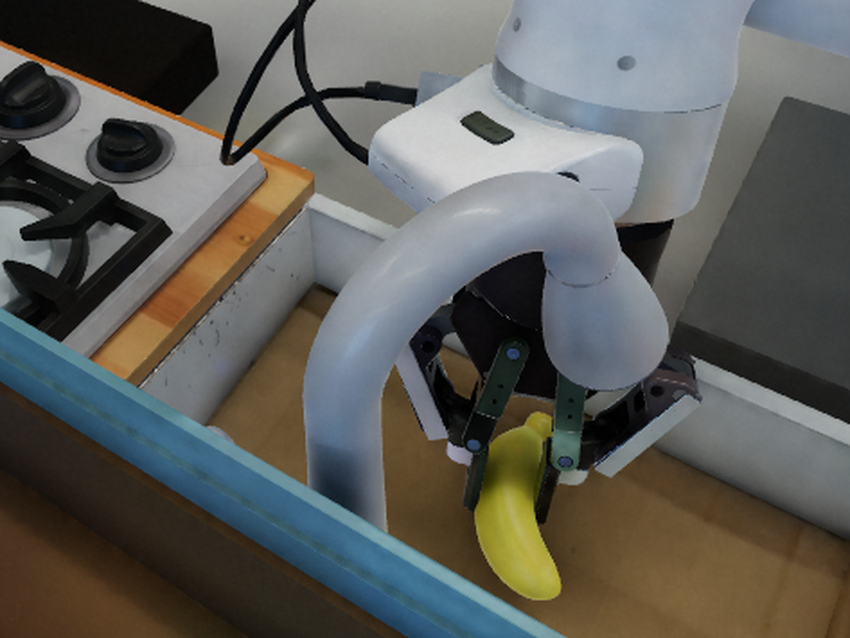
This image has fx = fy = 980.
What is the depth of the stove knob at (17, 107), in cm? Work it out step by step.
Real span ≈ 4.0 cm
Opposite edges: (0, 124), (51, 77)
Apparent span = √((51 − 0)² + (124 − 77)²) = 69 px
Distance = focal length × real span ÷ apparent span = 980 × 4.0 ÷ 69 = 56.8 cm
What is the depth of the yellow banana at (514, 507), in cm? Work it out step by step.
Real span ≈ 7.7 cm
Opposite edges: (511, 429), (519, 594)
Apparent span = √((519 − 511)² + (594 − 429)²) = 165 px
Distance = focal length × real span ÷ apparent span = 980 × 7.7 ÷ 165 = 45.7 cm
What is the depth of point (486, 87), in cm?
36.6
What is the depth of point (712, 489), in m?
0.495
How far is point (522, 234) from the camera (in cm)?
22.8
